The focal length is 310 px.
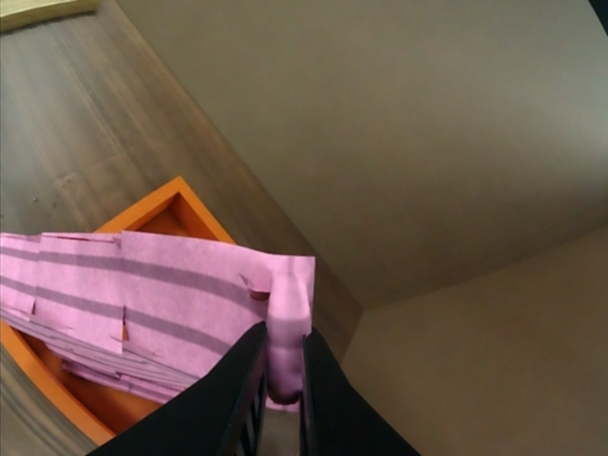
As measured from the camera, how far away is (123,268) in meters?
0.138

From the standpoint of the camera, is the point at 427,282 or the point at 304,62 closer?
the point at 304,62

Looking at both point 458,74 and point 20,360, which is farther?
point 458,74

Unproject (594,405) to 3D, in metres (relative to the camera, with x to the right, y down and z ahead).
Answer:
(0.360, 0.221, 0.208)

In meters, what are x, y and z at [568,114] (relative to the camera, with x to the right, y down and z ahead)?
(0.445, -0.191, 0.352)

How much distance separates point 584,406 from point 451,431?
196 millimetres

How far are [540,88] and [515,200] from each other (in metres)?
0.211

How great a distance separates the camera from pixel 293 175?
0.651 metres

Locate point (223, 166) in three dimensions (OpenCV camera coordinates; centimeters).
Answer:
(-17.5, -13.4, 64.2)

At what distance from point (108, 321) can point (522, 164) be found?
597 millimetres

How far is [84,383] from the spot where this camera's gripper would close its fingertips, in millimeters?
403

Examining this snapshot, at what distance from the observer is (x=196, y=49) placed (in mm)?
577

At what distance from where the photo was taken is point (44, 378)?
0.231m

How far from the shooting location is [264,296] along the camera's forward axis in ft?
0.298

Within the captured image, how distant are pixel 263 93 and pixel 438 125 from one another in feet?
1.137

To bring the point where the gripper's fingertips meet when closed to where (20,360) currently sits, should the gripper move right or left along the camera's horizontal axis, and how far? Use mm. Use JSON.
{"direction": "left", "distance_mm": 317}

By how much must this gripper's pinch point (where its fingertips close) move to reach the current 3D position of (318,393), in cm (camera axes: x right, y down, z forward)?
(0.8, -0.4, -4.0)

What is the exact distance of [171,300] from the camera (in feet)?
0.417

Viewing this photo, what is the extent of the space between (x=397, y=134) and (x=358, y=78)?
123mm

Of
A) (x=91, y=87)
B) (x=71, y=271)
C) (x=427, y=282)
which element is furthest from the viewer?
(x=427, y=282)

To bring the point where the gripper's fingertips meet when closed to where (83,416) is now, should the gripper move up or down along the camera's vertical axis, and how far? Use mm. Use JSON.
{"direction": "down", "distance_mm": 186}

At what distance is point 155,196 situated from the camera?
43.2cm

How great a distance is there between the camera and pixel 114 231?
0.367 meters

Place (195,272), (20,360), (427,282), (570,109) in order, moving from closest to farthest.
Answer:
(195,272)
(20,360)
(570,109)
(427,282)

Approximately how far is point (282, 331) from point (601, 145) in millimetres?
615

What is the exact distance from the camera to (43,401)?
25.3 cm

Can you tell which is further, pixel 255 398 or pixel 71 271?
pixel 71 271
